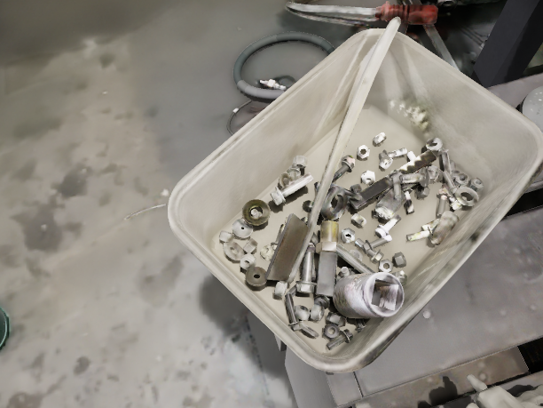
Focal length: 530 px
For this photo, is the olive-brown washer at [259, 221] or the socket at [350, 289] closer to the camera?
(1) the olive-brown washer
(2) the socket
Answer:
2
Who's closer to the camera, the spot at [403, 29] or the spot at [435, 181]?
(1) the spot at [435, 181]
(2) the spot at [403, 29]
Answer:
1
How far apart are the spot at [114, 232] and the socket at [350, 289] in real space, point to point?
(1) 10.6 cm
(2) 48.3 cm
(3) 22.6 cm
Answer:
2
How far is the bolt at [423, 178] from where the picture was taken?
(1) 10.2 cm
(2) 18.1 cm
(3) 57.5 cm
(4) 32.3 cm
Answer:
4
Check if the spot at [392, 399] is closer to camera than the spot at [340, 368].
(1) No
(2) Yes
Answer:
1
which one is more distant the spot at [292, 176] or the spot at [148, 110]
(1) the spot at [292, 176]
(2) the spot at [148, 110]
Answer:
2
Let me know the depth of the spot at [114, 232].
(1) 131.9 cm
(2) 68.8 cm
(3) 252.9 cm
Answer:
2
